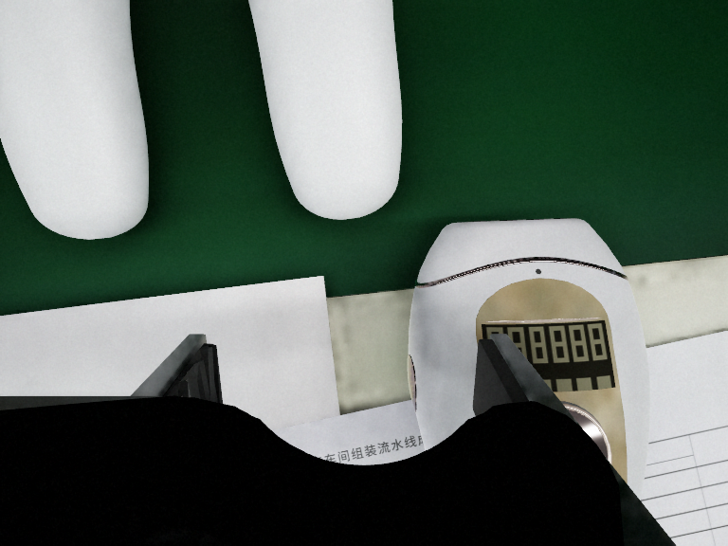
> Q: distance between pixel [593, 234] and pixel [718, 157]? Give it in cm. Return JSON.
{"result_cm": 9.0}
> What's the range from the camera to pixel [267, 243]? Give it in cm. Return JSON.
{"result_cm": 18.3}
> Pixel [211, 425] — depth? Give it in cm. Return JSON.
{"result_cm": 1.7}
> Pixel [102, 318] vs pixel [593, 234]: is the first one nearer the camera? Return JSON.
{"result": false}
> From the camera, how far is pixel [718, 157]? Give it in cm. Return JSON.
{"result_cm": 18.2}
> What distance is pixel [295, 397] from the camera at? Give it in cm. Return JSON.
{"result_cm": 17.7}
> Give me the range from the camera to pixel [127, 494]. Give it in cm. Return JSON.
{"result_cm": 1.6}
